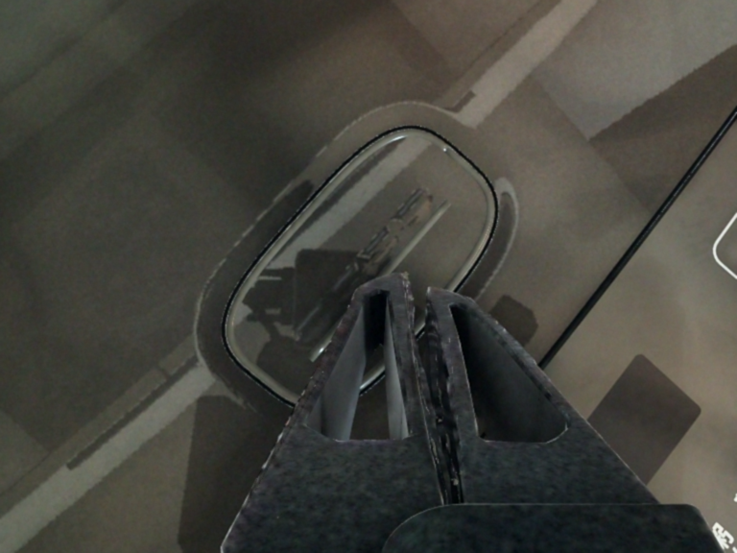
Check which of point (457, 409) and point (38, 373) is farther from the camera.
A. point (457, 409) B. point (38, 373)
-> B
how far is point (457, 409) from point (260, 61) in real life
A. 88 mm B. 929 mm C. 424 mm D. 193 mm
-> A
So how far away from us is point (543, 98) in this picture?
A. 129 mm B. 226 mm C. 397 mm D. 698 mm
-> A
